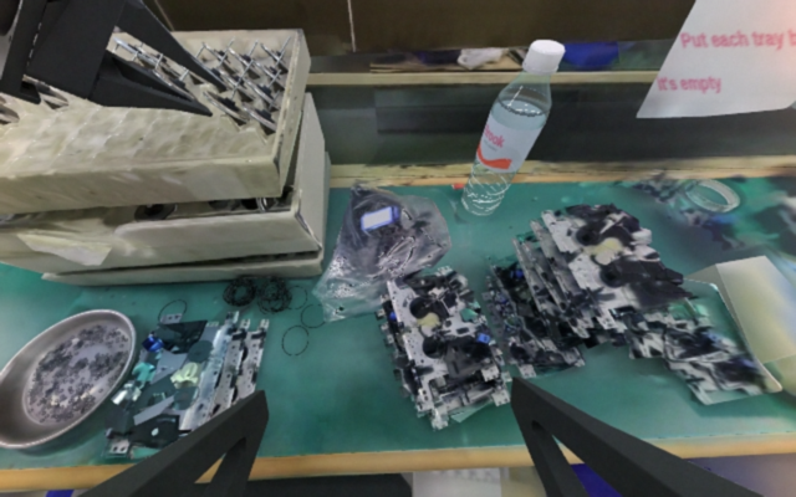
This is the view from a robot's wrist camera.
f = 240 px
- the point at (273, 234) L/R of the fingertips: left
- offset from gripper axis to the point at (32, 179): left: 25 cm, up: 9 cm
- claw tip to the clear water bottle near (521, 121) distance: 29 cm
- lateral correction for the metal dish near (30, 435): left: 36 cm
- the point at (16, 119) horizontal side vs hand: left
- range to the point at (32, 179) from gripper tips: 29 cm
